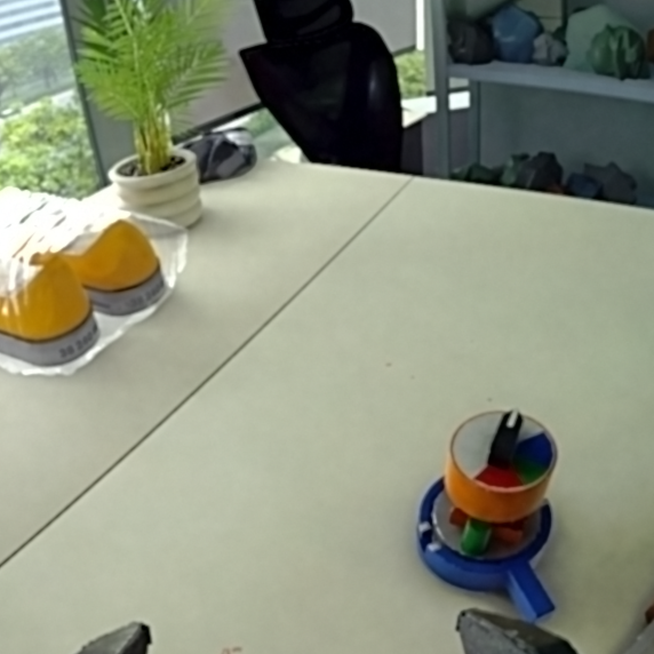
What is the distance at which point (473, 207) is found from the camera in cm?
61.9

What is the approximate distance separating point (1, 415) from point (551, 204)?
590 millimetres

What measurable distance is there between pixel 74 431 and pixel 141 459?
0.198ft

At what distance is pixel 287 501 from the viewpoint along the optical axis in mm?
322

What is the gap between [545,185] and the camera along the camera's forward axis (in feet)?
5.080

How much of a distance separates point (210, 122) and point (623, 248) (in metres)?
1.026

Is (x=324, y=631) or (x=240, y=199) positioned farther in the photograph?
(x=240, y=199)

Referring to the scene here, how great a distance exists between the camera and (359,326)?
1.498ft

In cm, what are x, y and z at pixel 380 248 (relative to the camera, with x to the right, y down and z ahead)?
(5.3, -7.6, 55.8)

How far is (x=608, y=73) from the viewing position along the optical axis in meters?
1.227

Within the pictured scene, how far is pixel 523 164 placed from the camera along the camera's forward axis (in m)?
1.566

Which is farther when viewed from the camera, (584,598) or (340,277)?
(340,277)

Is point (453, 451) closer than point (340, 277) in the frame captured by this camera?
Yes

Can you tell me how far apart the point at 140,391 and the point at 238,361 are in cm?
7.7

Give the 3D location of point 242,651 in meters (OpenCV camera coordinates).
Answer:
(-0.035, 0.158, 0.245)

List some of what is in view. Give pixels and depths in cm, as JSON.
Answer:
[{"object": "green potted plant", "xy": [175, 184], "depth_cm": 59.1}, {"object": "orange shoes", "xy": [16, 314], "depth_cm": 40.3}, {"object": "blue collar", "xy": [518, 571], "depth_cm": 25.0}, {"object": "round orange dial", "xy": [479, 471], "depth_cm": 24.0}]

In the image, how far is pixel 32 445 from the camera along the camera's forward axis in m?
0.357

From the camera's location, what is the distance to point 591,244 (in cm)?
53.2
